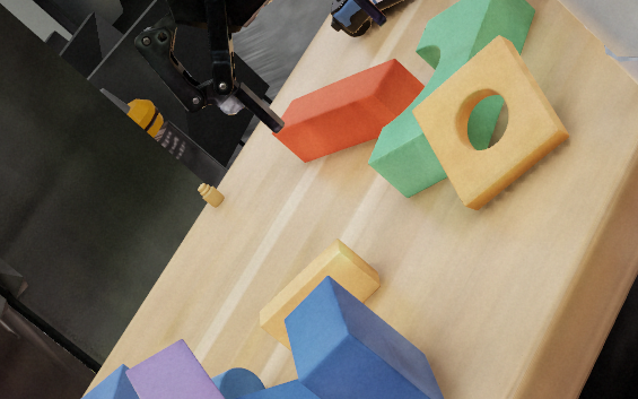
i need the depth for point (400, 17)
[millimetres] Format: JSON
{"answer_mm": 1262}
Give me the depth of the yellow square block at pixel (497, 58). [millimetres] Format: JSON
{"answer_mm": 897}
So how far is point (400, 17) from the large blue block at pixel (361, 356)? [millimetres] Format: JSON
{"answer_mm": 570}
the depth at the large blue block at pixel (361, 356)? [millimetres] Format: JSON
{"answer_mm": 745}
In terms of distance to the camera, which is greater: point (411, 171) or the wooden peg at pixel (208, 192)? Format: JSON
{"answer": "wooden peg at pixel (208, 192)"}
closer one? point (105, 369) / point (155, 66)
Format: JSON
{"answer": "point (155, 66)"}
